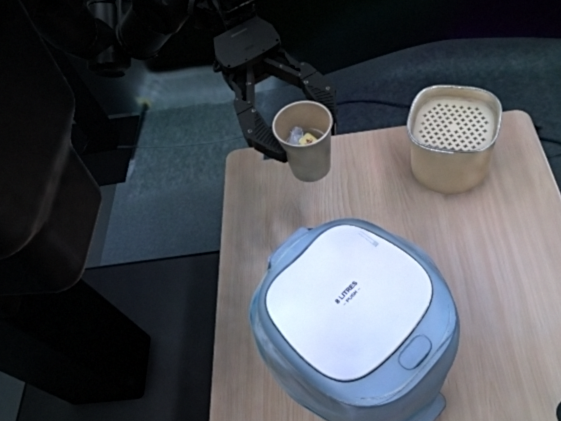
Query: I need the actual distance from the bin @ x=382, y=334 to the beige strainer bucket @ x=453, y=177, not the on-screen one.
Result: The direct distance between the bin @ x=382, y=334 and the beige strainer bucket @ x=453, y=177 works out to 16.3 inches.
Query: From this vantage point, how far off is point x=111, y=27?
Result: The camera sees point x=111, y=27 at a depth of 35.9 inches.
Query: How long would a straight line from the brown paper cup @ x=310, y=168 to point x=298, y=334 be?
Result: The straight-line distance between the brown paper cup @ x=310, y=168 and point x=298, y=334 is 7.5 inches.
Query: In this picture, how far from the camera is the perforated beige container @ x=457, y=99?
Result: Seen from the camera, the perforated beige container @ x=457, y=99 lies at a depth of 35.5 inches.
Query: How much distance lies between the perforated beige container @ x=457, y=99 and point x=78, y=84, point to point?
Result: Going straight from the perforated beige container @ x=457, y=99 to point x=78, y=84 covers 55.9 inches.
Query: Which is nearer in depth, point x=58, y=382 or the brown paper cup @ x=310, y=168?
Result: Weighing point x=58, y=382 against the brown paper cup @ x=310, y=168 for camera distance, the nearer is the brown paper cup @ x=310, y=168.
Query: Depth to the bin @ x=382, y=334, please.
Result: In this image, the depth of the bin @ x=382, y=334 is roughly 21.8 inches.
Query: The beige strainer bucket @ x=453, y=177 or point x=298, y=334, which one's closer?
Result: Between point x=298, y=334 and the beige strainer bucket @ x=453, y=177, the one that comes first in depth is point x=298, y=334.
